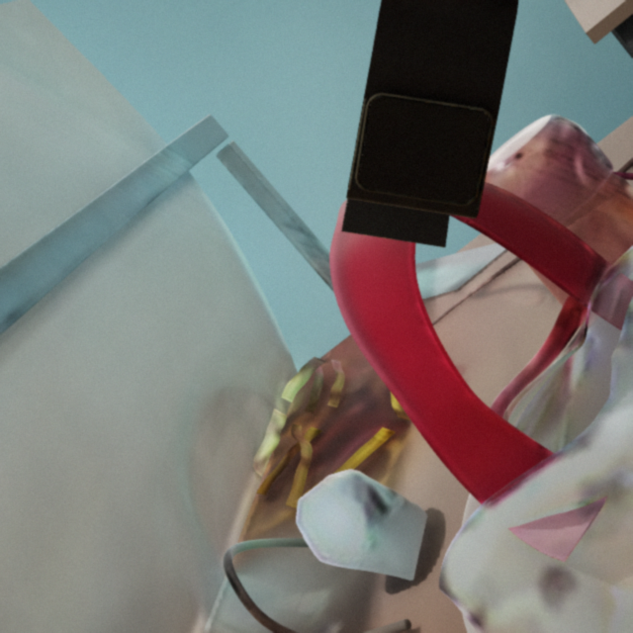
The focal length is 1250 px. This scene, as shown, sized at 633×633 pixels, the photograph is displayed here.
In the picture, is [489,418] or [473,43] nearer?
[473,43]

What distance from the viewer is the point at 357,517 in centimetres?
72.4

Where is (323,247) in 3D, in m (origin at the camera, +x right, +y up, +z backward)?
(0.008, 0.078, -1.418)

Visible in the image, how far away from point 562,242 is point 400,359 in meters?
0.185

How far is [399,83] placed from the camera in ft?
0.798

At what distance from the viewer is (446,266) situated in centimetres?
136.6

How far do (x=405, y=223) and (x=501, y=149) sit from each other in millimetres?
362

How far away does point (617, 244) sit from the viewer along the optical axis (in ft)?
2.120

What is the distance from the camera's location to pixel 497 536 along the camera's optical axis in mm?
415

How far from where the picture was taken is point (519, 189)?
0.644 metres

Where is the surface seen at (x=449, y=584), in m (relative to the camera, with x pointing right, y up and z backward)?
(0.044, -0.089, -0.417)

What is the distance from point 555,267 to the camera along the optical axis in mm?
552

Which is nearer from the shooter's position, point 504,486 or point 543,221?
point 504,486

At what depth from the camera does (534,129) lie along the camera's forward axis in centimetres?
65.9

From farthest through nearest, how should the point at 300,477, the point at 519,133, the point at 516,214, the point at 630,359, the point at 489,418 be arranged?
1. the point at 300,477
2. the point at 519,133
3. the point at 516,214
4. the point at 630,359
5. the point at 489,418

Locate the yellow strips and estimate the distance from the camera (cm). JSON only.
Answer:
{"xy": [299, 474], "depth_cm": 104.8}

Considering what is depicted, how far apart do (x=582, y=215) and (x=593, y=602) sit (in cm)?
27.9
